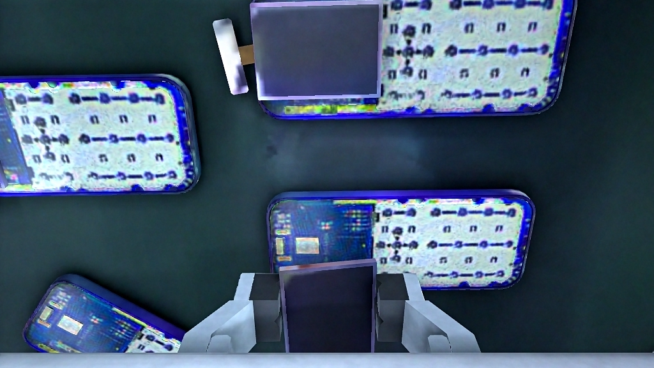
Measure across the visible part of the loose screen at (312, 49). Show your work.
Real size ≈ 5.8 cm
Opposite edges: (220, 52), (381, 48)
Apparent size = √((381 - 220)² + (52 - 48)²) = 161 px
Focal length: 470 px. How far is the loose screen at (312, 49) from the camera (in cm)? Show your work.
Depth = focal length × real size / apparent size = 470 × 5.8 / 161 = 16.9 cm
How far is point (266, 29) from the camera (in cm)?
16.4
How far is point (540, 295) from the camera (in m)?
0.228
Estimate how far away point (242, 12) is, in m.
0.173
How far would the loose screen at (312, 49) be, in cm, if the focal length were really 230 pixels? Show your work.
Depth = focal length × real size / apparent size = 230 × 5.8 / 161 = 8.3 cm
